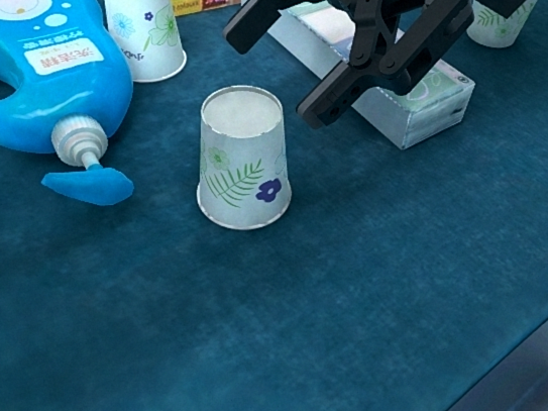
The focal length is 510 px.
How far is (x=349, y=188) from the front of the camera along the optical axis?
1.308 feet

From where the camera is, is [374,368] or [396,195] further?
[396,195]

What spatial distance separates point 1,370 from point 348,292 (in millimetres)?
213

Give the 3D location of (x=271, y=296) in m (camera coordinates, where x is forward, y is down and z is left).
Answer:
(0.336, 0.060, 0.001)

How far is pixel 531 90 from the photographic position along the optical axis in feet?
1.603

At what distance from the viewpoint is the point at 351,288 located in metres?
0.341

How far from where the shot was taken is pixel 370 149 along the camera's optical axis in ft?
1.402

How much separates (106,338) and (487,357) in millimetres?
234

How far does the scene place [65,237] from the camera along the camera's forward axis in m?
0.362

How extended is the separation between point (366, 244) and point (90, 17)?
0.304 meters

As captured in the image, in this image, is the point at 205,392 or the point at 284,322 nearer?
the point at 205,392

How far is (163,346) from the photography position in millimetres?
312

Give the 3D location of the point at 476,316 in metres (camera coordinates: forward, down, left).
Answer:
(0.330, 0.073, -0.133)

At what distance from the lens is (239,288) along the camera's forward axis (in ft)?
1.113

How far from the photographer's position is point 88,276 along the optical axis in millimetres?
342

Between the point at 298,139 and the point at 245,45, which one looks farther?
the point at 298,139

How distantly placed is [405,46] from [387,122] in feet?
0.577

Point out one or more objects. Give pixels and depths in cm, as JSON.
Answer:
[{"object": "blue detergent bottle", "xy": [71, 49], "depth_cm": 40.2}, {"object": "white paper cup", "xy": [227, 174], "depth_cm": 33.5}]
